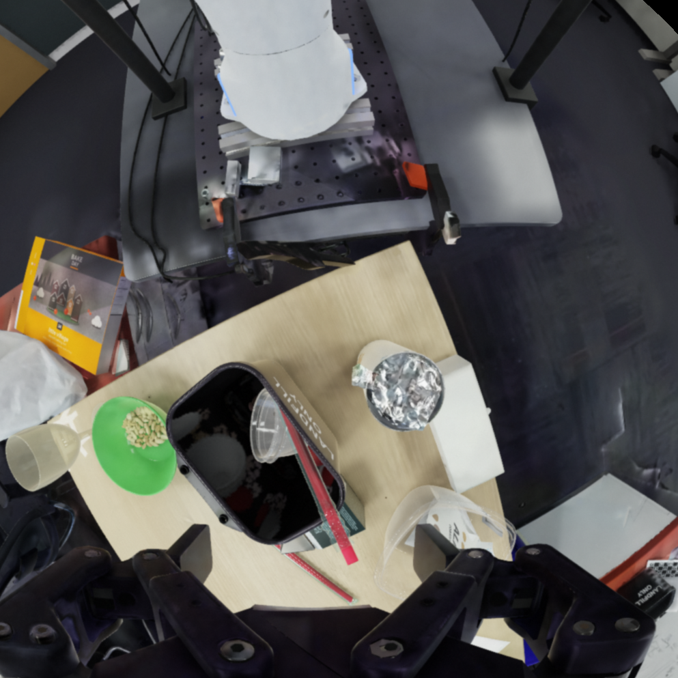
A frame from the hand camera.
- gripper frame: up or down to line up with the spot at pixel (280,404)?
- It's up in the gripper's frame.
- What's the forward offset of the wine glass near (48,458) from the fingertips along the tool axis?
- 19.8 centimeters more.
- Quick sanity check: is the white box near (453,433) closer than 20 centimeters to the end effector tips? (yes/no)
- no
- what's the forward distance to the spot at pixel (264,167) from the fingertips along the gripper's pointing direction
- The spot at pixel (264,167) is 21.1 centimeters ahead.
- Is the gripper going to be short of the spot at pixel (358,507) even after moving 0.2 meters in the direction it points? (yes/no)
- yes
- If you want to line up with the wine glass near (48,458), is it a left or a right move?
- Should be left.
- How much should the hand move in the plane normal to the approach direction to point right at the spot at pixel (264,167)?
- You'd move 6.1 centimeters left and 36.1 centimeters up.
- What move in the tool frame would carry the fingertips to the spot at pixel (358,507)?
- Move 6.7 centimeters right, 8.8 centimeters down and 33.7 centimeters forward.
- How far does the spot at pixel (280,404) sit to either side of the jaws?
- For the spot at pixel (280,404): 3.0 centimeters left.
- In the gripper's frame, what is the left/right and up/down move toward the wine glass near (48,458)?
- It's 33.4 centimeters left and 1.4 centimeters down.
